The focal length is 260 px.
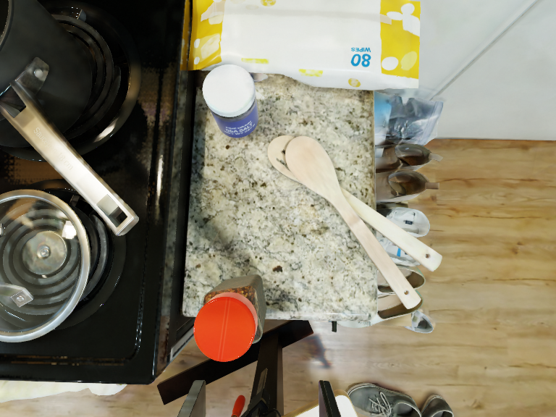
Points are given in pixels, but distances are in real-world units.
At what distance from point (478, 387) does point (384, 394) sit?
0.43m

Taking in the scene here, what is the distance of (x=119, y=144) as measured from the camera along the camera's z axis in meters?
0.35

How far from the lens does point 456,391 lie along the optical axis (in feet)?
3.77

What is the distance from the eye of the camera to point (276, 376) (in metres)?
0.73

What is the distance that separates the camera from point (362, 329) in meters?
1.18

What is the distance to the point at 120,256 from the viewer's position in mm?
329

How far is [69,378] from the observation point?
31.0cm

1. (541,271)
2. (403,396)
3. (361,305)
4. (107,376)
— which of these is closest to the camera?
(107,376)

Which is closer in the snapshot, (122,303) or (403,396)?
(122,303)

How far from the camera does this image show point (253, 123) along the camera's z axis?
1.263 ft

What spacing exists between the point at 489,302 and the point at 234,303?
1.42 metres

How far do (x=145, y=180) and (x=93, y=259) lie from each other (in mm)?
113

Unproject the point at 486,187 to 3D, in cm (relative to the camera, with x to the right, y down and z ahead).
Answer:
(99.4, -10.2, 125.8)

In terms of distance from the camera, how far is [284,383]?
1157 millimetres

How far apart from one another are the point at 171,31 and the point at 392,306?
799 mm

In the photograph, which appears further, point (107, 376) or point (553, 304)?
point (553, 304)

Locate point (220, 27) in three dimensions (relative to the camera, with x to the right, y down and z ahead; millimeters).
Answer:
(-82, -258, 377)
